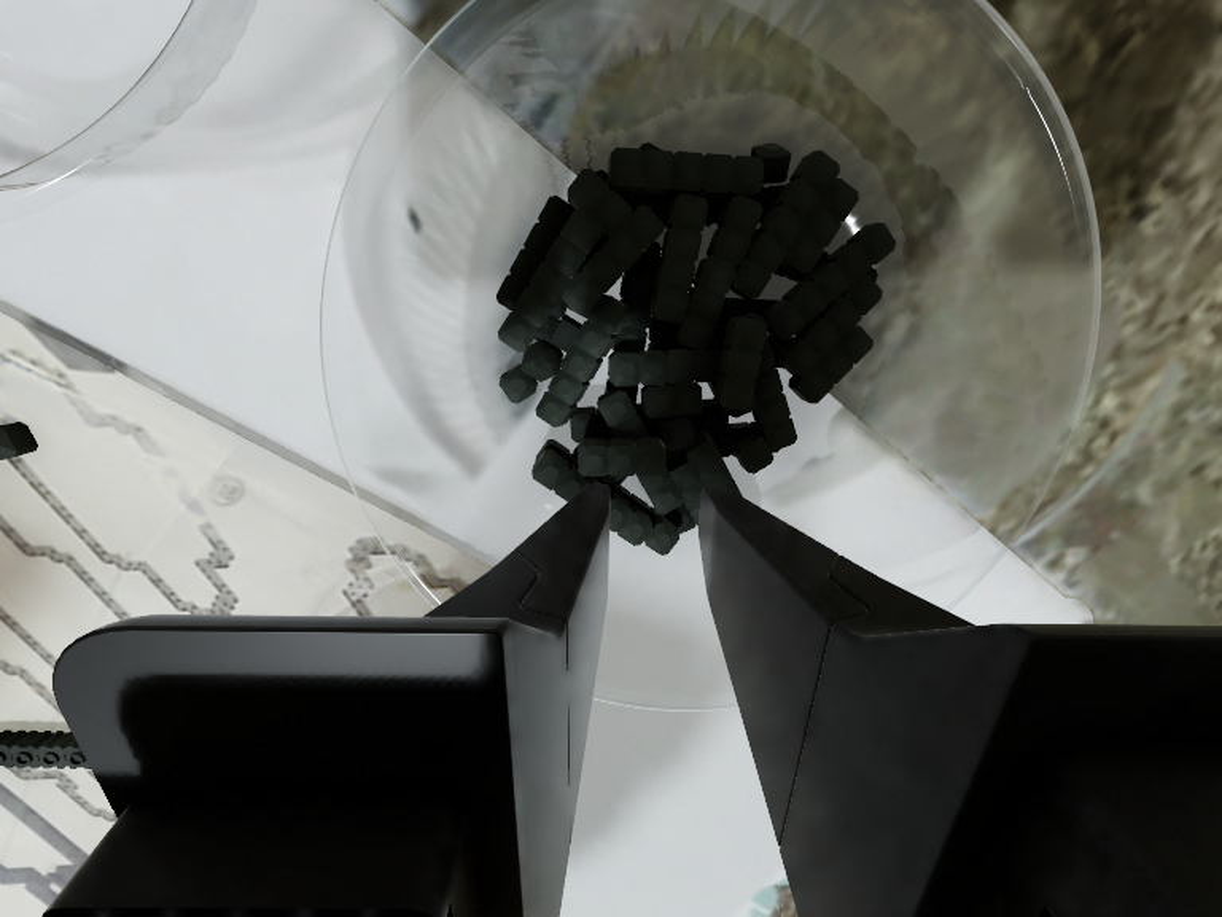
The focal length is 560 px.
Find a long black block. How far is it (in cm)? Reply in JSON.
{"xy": [680, 263], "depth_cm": 14.1}
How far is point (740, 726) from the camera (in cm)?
20.2
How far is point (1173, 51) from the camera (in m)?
0.15
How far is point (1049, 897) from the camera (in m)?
0.04
